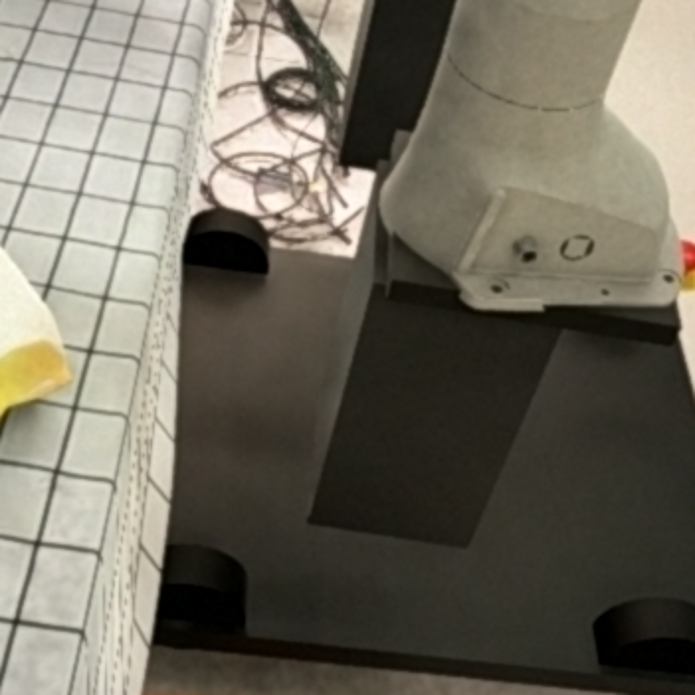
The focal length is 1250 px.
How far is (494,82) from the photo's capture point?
0.77 meters

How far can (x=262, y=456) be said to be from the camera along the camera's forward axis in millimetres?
1394

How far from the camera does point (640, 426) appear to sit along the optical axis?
1531 mm

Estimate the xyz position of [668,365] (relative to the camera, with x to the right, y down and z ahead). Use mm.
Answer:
(408, 21, 1613)

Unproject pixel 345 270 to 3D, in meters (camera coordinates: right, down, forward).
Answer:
(-0.003, -0.102, 1.625)

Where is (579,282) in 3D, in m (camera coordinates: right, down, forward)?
(0.161, -0.046, 0.873)

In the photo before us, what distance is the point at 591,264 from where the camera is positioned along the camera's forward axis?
86.8 cm

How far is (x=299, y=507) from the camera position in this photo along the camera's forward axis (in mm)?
1357

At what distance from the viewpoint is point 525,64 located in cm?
75.6

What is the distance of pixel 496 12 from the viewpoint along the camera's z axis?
2.444 ft

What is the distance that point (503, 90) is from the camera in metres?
0.77

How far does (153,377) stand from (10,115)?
23.0cm

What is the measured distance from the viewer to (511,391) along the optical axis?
37.15 inches
